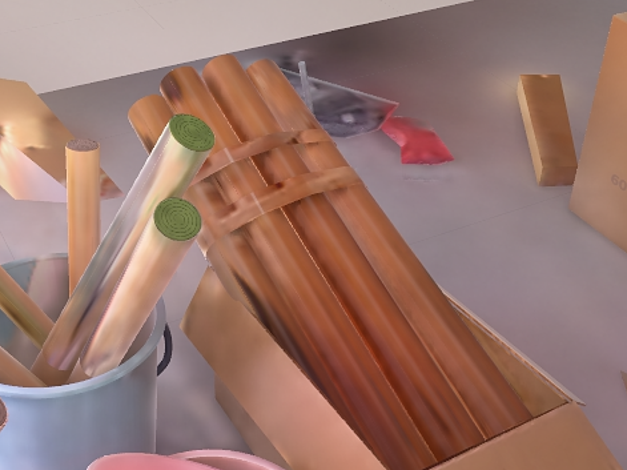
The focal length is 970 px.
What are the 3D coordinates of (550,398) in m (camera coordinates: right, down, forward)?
(0.360, 0.249, 1.488)

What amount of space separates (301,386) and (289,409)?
0.150 ft

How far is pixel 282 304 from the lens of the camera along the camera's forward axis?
63.96 inches

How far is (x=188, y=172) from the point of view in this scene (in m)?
1.27

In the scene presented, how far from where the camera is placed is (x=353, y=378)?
1542 mm

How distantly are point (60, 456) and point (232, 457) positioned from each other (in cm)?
31.6

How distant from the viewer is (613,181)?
7.639 ft

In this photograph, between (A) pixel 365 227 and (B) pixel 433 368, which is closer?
(B) pixel 433 368

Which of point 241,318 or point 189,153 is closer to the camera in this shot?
point 189,153

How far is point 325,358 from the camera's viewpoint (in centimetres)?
157.4

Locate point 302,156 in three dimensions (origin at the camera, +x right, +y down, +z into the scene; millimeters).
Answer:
(-20, -148, 1828)

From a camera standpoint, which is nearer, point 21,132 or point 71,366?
point 71,366

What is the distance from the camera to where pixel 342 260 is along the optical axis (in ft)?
5.40

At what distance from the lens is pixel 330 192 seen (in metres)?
1.77

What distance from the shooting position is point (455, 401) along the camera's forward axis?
151.9 cm

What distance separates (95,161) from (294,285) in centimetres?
39.0

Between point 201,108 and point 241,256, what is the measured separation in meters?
0.31
